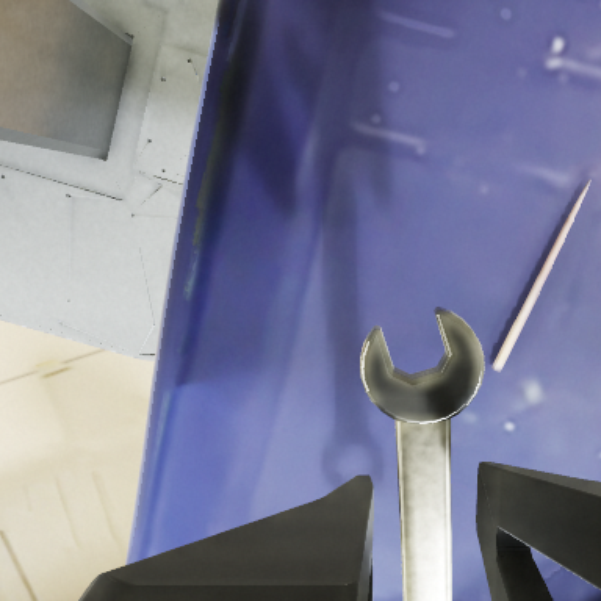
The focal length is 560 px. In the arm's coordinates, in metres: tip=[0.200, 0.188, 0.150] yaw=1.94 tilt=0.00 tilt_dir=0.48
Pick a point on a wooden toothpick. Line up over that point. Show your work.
Wooden toothpick: pixel (525, 310)
Going straight down, the gripper lands at: (400, 408)
Error right in the picture: about 0.034 m
Error up in the picture: about 0.029 m
Picture right, in the arm's axes = (cos(yaw), sin(yaw)) = (cos(1.94), sin(1.94)) = (-0.361, 0.933)
Picture up, in the arm's axes = (-sin(yaw), cos(yaw)) = (-0.933, -0.361)
Move = error right * picture right + error up * picture up = 0.034 * (-0.361, 0.933) + 0.029 * (-0.933, -0.361) = (-0.039, 0.021) m
Goal = tip + move = (0.200, 0.188) + (-0.039, 0.021) = (0.161, 0.209) m
Distance to move = sqrt((-0.039)^2 + 0.021^2) = 0.044 m
Lined up already (within 0.02 m)? 0.044 >= 0.02, so no
